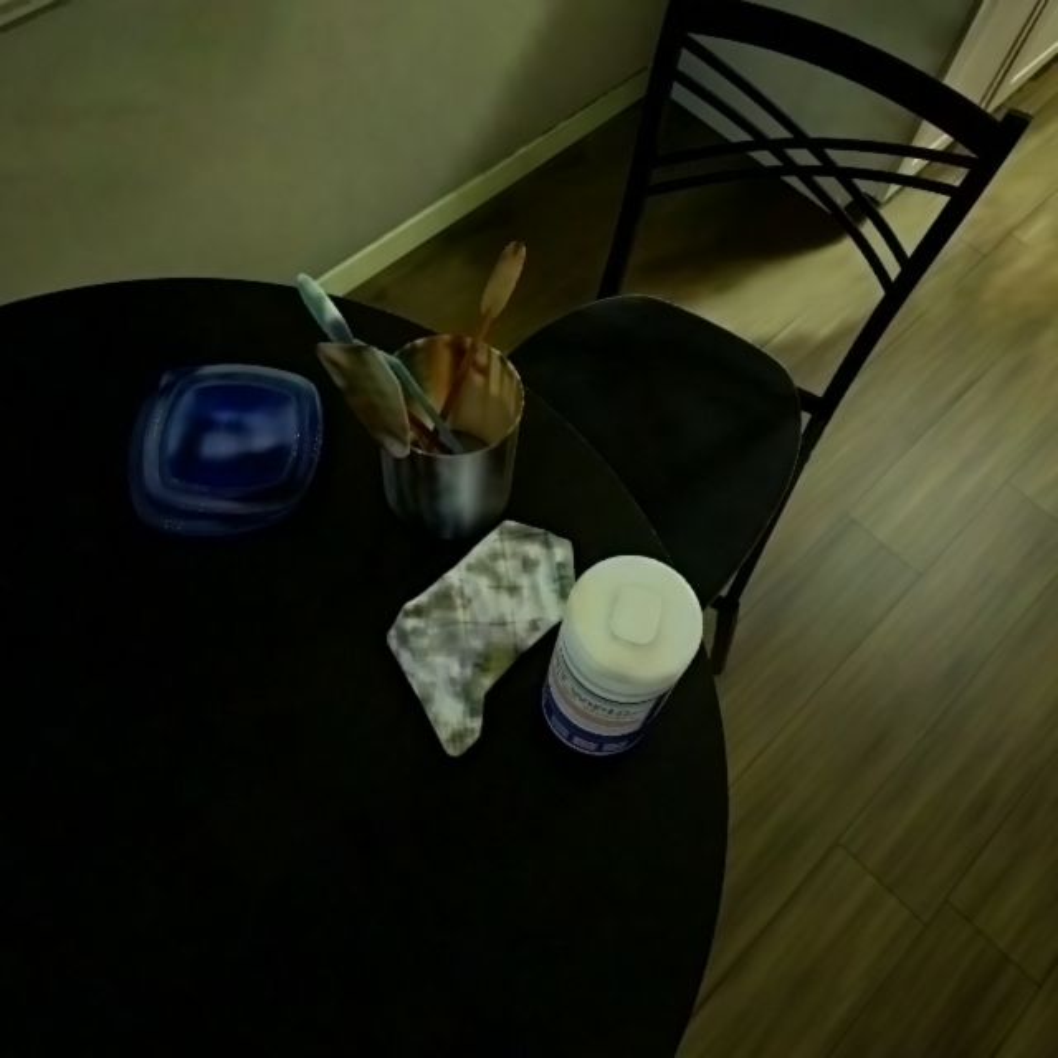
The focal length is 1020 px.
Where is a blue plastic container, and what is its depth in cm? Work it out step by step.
Location: (187, 442)
Edges: (142, 438), (322, 438)
Span in the image = 322 − 142 = 180 px
Physical span ≈ 17.7 cm
Distance from the camera = focal length × physical span ÷ span in the image = 1020 × 17.7 ÷ 180 = 100.3 cm
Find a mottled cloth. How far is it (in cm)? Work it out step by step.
Location: (536, 574)
Edges: (421, 700), (541, 529)
Span in the image = √((541 − 421)² + (700 − 529)²) = 209 px
Physical span ≈ 20.6 cm
Distance from the camera = focal length × physical span ÷ span in the image = 1020 × 20.6 ÷ 209 = 100.5 cm
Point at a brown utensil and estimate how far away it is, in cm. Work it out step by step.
Location: (384, 400)
Edges: (341, 343), (409, 446)
Span in the image = √((409 − 341)² + (446 − 343)²) = 123 px
Physical span ≈ 10.5 cm
Distance from the camera = focal length × physical span ÷ span in the image = 1020 × 10.5 ÷ 123 = 87.1 cm
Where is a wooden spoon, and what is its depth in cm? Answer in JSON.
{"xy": [513, 266], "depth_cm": 93.4}
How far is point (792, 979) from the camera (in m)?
1.577
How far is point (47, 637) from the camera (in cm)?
94.7
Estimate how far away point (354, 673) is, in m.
0.955
